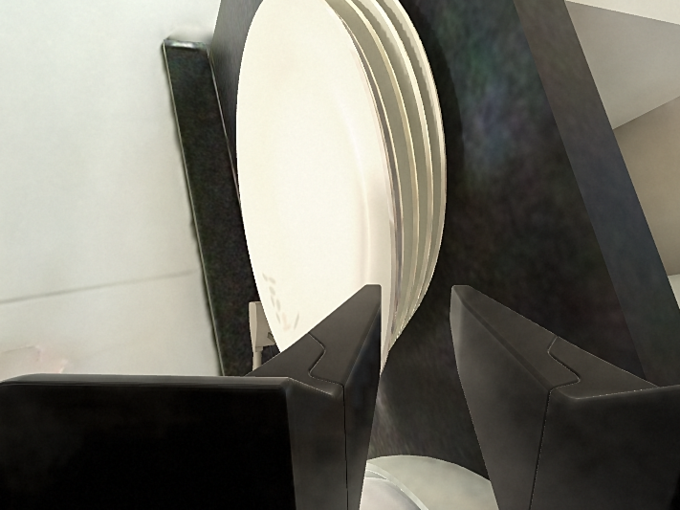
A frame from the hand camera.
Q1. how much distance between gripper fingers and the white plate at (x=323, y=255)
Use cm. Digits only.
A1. 10.7

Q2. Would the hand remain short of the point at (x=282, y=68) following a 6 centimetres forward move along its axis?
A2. Yes.

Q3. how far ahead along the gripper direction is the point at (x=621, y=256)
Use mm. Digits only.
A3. 28

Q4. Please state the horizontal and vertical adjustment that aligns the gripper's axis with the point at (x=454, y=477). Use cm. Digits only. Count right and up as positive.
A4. 1.7, -7.4

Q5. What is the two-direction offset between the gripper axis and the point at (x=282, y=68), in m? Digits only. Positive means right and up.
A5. -0.060, 0.062

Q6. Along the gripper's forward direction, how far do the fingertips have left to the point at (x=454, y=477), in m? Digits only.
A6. 0.012

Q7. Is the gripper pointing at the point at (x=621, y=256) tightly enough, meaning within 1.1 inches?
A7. No.

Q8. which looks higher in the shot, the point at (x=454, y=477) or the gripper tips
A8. The gripper tips.

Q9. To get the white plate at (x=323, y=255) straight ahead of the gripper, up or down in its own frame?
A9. down

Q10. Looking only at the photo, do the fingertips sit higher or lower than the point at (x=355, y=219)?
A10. Lower.

